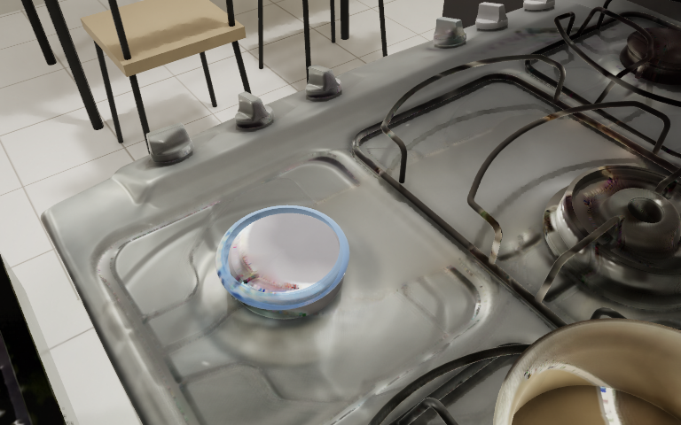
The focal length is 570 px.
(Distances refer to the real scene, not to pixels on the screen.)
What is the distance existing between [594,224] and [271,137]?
291mm

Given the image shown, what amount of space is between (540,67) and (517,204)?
23.6cm

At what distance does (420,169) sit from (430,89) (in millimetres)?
126

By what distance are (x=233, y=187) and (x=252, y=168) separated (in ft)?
0.09

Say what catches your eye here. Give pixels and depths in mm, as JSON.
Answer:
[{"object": "stove knob", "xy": [443, 27], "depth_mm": 672}, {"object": "grate", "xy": [428, 400], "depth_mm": 321}, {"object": "chair", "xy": [135, 25], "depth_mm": 1702}]

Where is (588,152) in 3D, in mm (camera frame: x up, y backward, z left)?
(57, -547, -237)

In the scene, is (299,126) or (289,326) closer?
(289,326)

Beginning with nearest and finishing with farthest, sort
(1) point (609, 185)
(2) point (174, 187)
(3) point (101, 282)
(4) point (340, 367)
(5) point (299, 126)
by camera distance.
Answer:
1. (4) point (340, 367)
2. (3) point (101, 282)
3. (1) point (609, 185)
4. (2) point (174, 187)
5. (5) point (299, 126)

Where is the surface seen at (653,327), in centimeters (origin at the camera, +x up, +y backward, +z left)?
(-4.4, -21.8, -11.9)

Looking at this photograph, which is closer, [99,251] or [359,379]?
[359,379]

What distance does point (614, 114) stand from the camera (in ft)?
1.94

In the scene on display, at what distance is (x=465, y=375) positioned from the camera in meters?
0.37

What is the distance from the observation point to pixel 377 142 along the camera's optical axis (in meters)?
0.56

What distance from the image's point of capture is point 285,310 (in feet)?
1.30

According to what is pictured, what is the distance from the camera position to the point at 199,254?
18.00 inches

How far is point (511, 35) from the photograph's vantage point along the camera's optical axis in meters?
0.68

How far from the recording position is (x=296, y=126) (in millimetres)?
555

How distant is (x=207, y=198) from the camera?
1.639 ft
